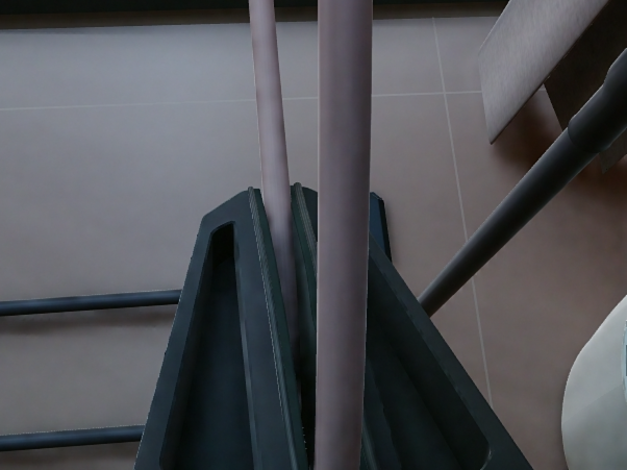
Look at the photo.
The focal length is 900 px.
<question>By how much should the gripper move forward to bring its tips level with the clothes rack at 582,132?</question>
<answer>28.2 centimeters.</answer>
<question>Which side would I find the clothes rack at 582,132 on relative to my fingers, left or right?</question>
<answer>For the clothes rack at 582,132, it's right.</answer>
